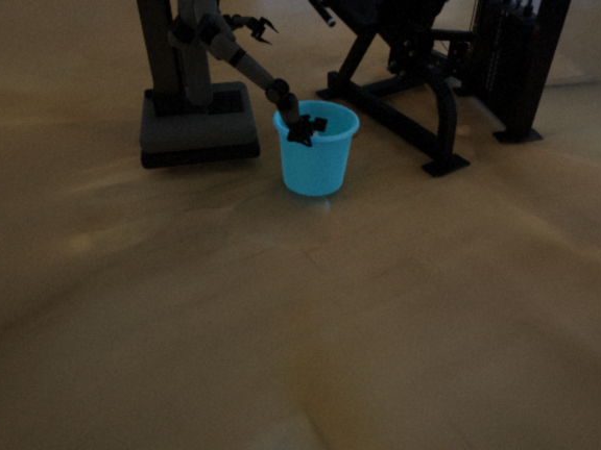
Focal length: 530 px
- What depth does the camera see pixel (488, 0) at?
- ~2.47m.
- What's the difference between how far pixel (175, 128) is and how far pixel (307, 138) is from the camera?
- ~0.33m.
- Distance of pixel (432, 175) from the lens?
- ~2.18m.
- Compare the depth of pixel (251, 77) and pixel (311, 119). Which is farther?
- Pixel (311, 119).
